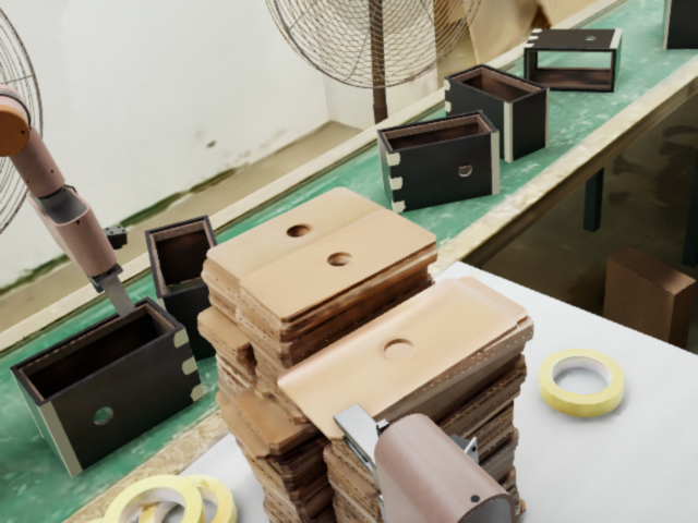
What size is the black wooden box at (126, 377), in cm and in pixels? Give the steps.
Real size ≈ 22.5 cm
Edges: (36, 424), (189, 345)
Apparent size = √((189 − 36)² + (424 − 345)²) = 172 px
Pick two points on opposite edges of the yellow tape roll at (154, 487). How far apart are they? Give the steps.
Real size ≈ 10.9 cm
Edges: (114, 499), (202, 499)
Apparent size = 202 − 114 = 88 px
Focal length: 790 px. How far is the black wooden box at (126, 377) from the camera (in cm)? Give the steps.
Depth = focal length × real size / apparent size = 790 × 22.5 / 172 = 103.3 cm
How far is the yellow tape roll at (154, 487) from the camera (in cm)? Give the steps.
Depth = focal length × real size / apparent size = 790 × 10.9 / 88 = 97.9 cm
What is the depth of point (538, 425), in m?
1.02
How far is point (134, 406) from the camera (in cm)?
107.8
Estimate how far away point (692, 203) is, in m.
2.33
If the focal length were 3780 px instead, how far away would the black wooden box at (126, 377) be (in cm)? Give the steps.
Depth = focal length × real size / apparent size = 3780 × 22.5 / 172 = 494.5 cm
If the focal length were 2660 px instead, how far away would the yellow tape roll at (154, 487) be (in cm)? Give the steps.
Depth = focal length × real size / apparent size = 2660 × 10.9 / 88 = 329.5 cm
